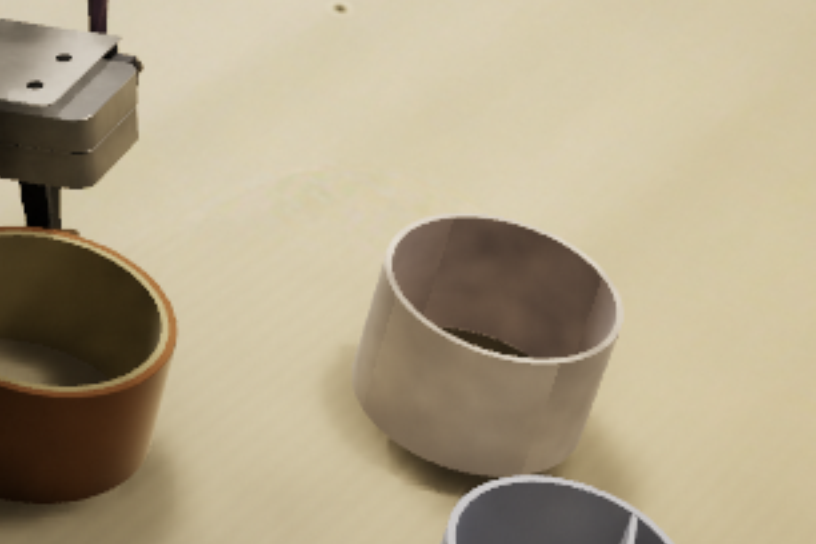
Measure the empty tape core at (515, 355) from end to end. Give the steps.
Physical size ≈ 7.8 cm
Edges: (370, 307), (599, 383)
Size in the image = √((599 - 370)² + (383 - 307)²) = 241 px
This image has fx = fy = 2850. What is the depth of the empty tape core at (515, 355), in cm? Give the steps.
Depth = focal length × physical size / size in the image = 2850 × 7.8 / 241 = 92.2 cm
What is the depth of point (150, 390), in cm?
87.4
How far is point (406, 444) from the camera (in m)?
0.93
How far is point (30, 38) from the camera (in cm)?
85.4
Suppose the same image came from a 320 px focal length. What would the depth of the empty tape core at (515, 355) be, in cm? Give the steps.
Depth = focal length × physical size / size in the image = 320 × 7.8 / 241 = 10.4 cm
